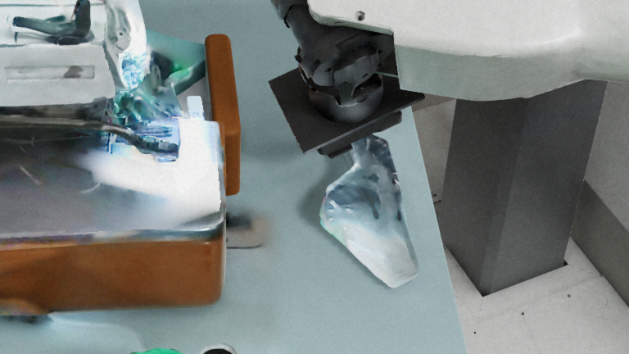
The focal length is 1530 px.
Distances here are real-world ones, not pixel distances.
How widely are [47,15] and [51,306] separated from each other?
0.729 ft

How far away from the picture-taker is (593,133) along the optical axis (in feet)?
5.561

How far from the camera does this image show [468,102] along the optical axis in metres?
1.701

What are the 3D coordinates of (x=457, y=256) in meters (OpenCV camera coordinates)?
(0.174, 0.097, 1.856)

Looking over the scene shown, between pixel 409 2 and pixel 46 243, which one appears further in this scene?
pixel 46 243

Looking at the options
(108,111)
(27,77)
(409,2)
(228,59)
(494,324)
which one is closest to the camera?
(409,2)

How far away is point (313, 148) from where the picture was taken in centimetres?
115.3

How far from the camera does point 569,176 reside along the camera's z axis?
1.732m

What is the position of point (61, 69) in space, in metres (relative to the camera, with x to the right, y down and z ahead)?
(-0.178, -0.076, 1.074)

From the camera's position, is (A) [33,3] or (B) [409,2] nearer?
(B) [409,2]

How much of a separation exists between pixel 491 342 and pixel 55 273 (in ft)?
2.551

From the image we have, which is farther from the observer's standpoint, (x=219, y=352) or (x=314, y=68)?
(x=219, y=352)

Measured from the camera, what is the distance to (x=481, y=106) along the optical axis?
1.677m

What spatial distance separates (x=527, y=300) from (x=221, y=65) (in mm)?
710

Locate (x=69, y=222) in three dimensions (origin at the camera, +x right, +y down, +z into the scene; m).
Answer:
(-0.176, 0.033, 1.093)

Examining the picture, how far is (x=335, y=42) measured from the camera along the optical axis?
101.3cm

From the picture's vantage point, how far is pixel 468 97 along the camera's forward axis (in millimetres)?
1063

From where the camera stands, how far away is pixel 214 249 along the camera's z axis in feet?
3.664

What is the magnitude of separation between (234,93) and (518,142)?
507mm

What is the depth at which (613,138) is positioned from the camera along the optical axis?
1.783 m

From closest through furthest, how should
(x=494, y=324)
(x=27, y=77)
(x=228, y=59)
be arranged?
(x=27, y=77) → (x=228, y=59) → (x=494, y=324)

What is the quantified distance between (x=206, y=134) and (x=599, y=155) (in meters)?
0.764

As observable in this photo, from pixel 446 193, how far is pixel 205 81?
616mm
